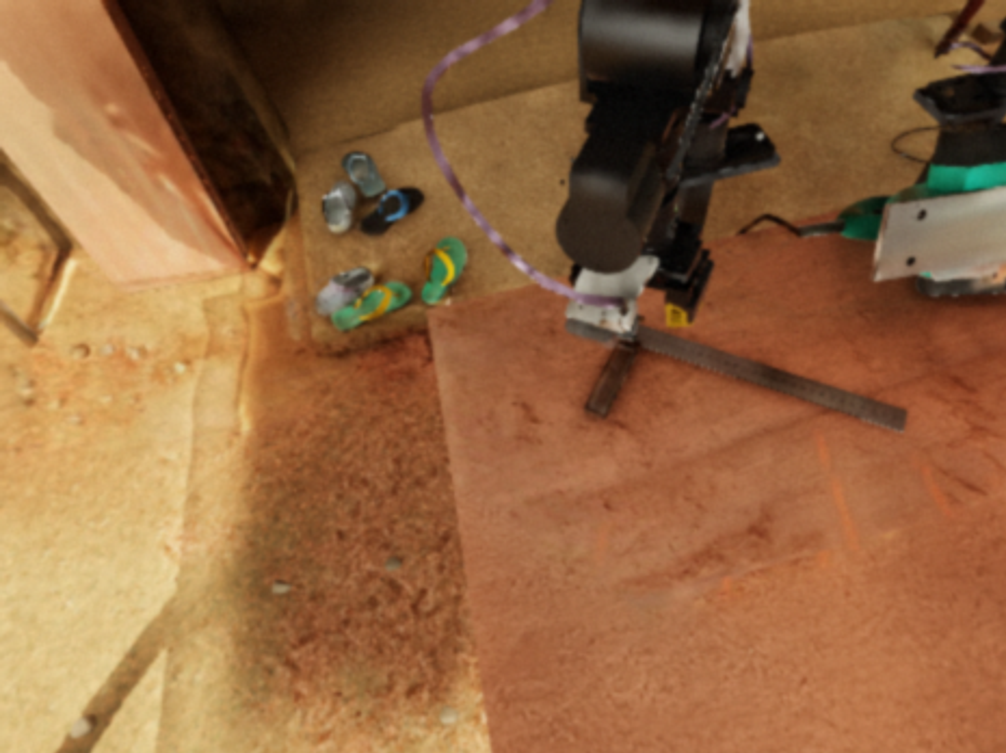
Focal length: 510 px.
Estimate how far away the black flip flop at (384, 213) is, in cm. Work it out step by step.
Physical size ≈ 22.5 cm
Endpoints: (361, 231), (418, 188)
Apparent size = √((418 − 361)² + (231 − 188)²) = 71 px
Depth = focal length × physical size ÷ apparent size = 510 × 22.5 ÷ 71 = 161.6 cm
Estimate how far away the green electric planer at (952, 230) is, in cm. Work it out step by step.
Physical size ≈ 17.1 cm
Endpoints: (952, 128), (952, 293)
Apparent size = 293 − 128 = 165 px
Depth = focal length × physical size ÷ apparent size = 510 × 17.1 ÷ 165 = 52.9 cm
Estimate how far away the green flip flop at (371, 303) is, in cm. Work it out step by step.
Physical size ≈ 23.6 cm
Endpoints: (332, 322), (408, 287)
Apparent size = √((408 − 332)² + (322 − 287)²) = 84 px
Depth = focal length × physical size ÷ apparent size = 510 × 23.6 ÷ 84 = 143.3 cm
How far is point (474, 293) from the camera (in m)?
1.473
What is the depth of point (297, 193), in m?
1.739
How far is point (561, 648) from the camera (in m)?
0.424
